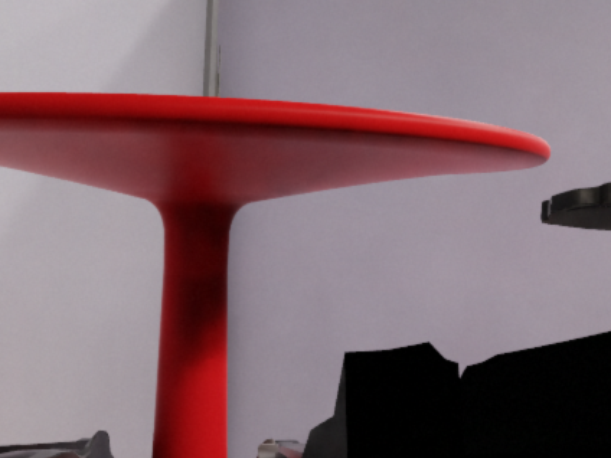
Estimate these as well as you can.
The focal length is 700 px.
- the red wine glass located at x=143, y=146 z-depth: 2.1 inches.
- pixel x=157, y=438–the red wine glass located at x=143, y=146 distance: 1.6 inches.
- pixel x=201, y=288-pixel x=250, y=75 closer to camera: Pixel x=201, y=288.
